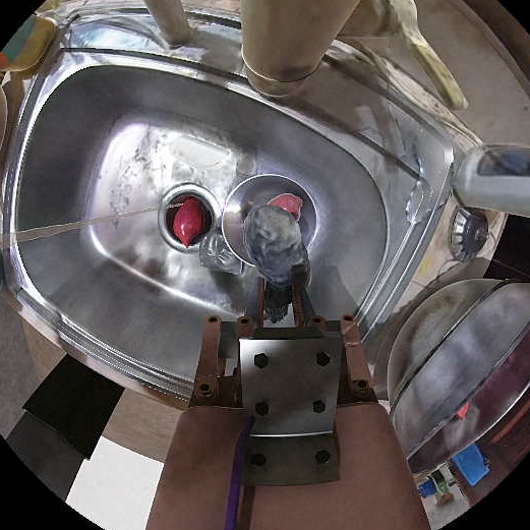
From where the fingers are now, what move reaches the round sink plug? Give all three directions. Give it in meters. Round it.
Right: 0.22 m, then up: 0.05 m, then forward: 0.02 m
